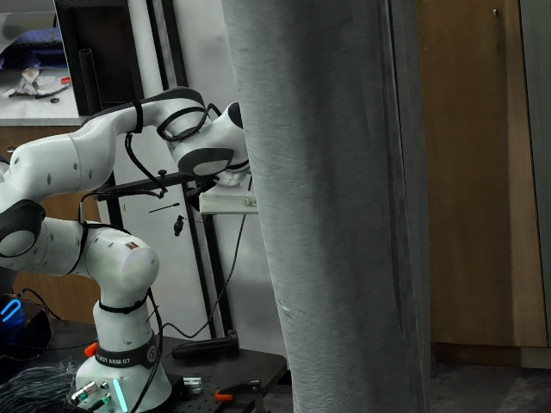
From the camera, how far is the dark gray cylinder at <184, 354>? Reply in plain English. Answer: About 11.3ft.
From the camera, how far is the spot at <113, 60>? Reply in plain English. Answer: About 14.4ft.
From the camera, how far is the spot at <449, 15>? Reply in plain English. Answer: About 13.6ft.
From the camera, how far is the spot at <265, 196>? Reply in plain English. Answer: About 8.4ft.
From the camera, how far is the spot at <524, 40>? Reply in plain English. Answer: About 13.5ft.
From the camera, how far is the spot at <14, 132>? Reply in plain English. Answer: About 15.7ft.
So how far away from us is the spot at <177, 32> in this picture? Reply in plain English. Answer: Close to 14.0ft.
